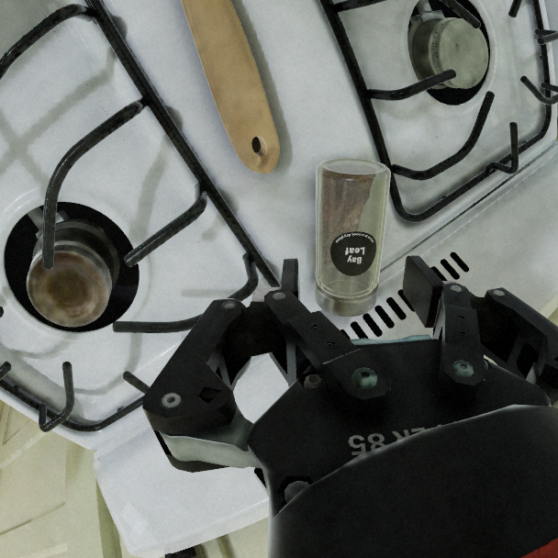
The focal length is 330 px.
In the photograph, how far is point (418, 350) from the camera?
0.303 feet

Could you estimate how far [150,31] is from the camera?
0.12 m

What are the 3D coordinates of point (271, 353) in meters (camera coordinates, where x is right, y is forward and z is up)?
(-0.003, 0.127, -0.029)

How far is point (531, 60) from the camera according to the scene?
0.20 metres

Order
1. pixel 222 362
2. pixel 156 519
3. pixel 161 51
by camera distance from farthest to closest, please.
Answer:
pixel 156 519, pixel 161 51, pixel 222 362

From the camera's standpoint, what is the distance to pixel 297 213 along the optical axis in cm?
20.3

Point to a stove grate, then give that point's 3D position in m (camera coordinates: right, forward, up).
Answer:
[143,85], at (-0.068, 0.132, 0.093)

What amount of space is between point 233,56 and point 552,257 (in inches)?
10.92

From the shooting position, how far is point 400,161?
236mm

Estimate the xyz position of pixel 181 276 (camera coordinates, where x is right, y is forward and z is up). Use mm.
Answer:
(-69, 226, 2)

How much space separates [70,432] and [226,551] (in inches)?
6.96

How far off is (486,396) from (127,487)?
0.29 metres

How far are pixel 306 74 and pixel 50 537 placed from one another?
913 mm

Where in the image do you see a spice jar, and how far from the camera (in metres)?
[343,204], 0.166 metres

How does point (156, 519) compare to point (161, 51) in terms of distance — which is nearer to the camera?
point (161, 51)

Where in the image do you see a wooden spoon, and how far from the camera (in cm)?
[235,57], 12.9 cm

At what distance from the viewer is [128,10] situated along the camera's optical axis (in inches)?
4.27

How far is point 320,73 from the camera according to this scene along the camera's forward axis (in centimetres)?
15.8

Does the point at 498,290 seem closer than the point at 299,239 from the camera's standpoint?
Yes

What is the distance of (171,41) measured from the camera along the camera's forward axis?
12.5cm
